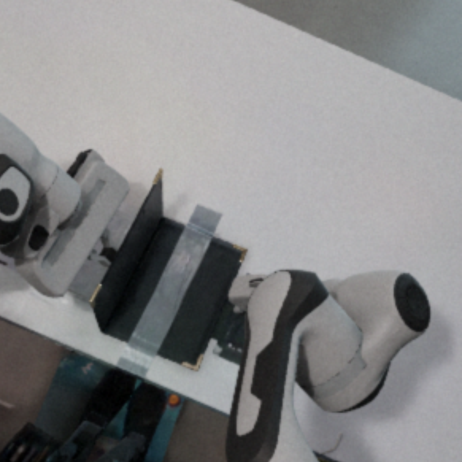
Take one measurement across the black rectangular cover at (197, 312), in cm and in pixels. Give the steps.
True span ≈ 22.7 cm
Opposite edges: (177, 363), (226, 241)
Span in pixels = √((226 - 177)² + (363 - 241)²) = 131 px
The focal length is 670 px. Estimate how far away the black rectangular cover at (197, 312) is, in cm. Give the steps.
Distance = focal length × true span / span in pixels = 670 × 22.7 / 131 = 116.1 cm
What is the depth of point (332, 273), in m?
1.183
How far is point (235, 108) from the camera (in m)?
1.283
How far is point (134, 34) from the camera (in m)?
1.307
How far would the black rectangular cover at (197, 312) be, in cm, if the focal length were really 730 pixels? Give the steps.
Distance = focal length × true span / span in pixels = 730 × 22.7 / 131 = 126.5 cm
